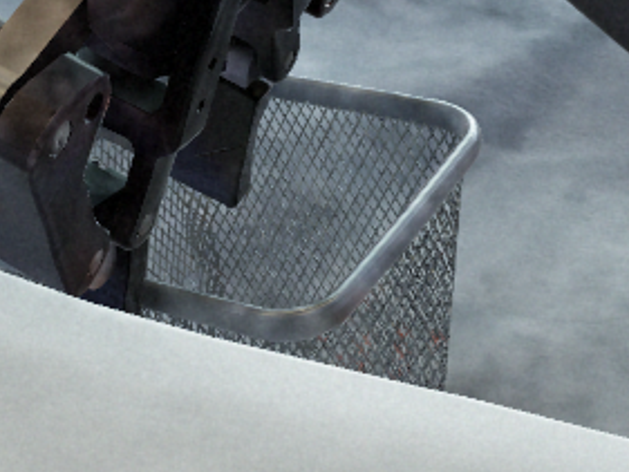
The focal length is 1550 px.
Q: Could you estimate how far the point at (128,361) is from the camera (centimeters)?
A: approximately 18.2 cm
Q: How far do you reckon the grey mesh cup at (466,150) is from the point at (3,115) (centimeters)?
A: approximately 16.1 cm
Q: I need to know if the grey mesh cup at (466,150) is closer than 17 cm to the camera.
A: no
